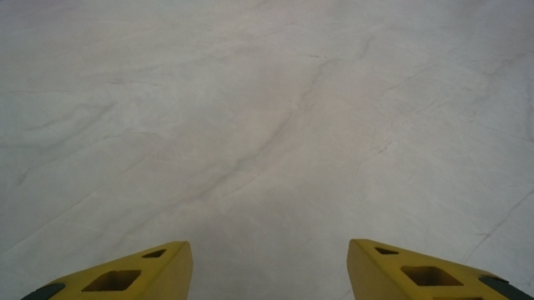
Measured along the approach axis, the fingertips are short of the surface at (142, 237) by 59 mm.
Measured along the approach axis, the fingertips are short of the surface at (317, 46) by 207 mm.
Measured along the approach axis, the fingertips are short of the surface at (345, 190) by 81 mm.
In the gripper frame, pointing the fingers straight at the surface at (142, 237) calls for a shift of 81 mm left and 47 mm down.
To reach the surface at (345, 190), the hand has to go right.
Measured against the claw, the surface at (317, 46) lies right.
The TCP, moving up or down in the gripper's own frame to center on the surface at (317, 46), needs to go 64 mm up.
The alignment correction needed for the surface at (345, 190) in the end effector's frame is 54 mm right and 26 mm down.
